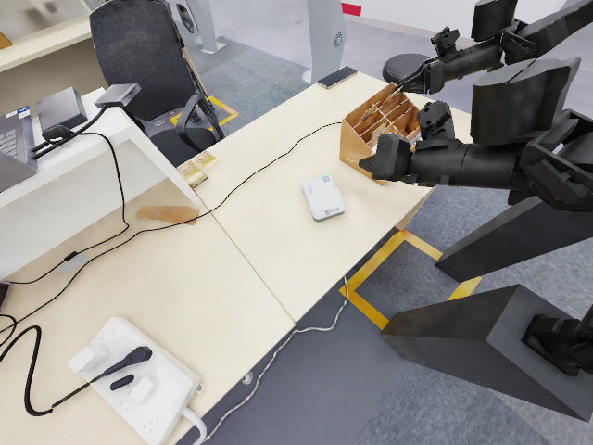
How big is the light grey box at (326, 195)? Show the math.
True span ≈ 8.9 cm
Edge pixels: (306, 203), (339, 191)
Apparent span = sqrt((339 - 306)^2 + (203 - 191)^2) = 35 px
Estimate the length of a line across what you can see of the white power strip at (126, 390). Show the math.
True span ≈ 21.8 cm
Edge pixels: (76, 354), (175, 426)
Apparent span = sqrt((175 - 76)^2 + (426 - 354)^2) = 122 px
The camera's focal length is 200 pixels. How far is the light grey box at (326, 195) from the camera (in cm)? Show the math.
Distance = focal length * true span / apparent span = 200 * 8.9 / 35 = 50.9 cm
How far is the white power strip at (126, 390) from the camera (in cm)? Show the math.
Distance = focal length * true span / apparent span = 200 * 21.8 / 122 = 35.7 cm
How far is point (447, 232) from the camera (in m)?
1.193
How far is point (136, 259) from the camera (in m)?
0.498
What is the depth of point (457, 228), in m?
1.197
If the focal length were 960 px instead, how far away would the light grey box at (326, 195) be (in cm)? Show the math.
Distance = focal length * true span / apparent span = 960 * 8.9 / 35 = 244.1 cm
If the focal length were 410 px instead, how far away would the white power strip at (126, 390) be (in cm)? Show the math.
Distance = focal length * true span / apparent span = 410 * 21.8 / 122 = 73.3 cm
